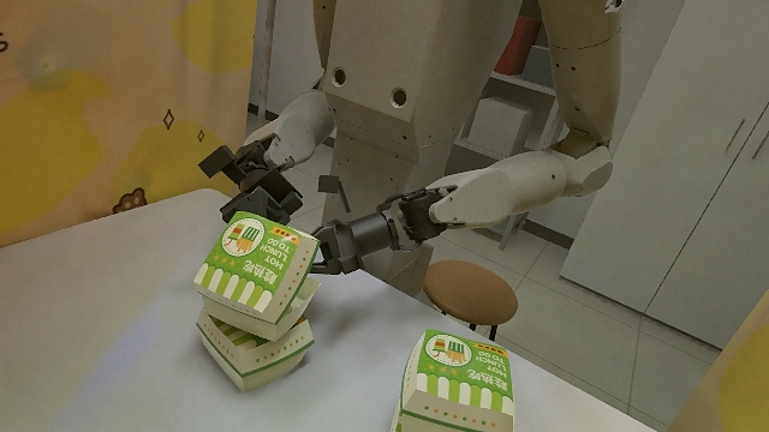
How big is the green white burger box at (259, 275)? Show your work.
True size ~ 14.5 cm
Edges: (234, 326), (285, 225)
Size in pixels = sqrt((285 - 234)**2 + (326 - 225)**2) = 113 px
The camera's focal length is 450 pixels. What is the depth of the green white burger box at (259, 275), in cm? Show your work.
Depth = focal length * true size / size in pixels = 450 * 14.5 / 113 = 57.7 cm
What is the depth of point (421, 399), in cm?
46.3
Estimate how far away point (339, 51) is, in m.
0.750
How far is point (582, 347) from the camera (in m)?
2.045
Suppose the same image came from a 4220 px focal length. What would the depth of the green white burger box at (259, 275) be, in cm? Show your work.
Depth = focal length * true size / size in pixels = 4220 * 14.5 / 113 = 541.5 cm
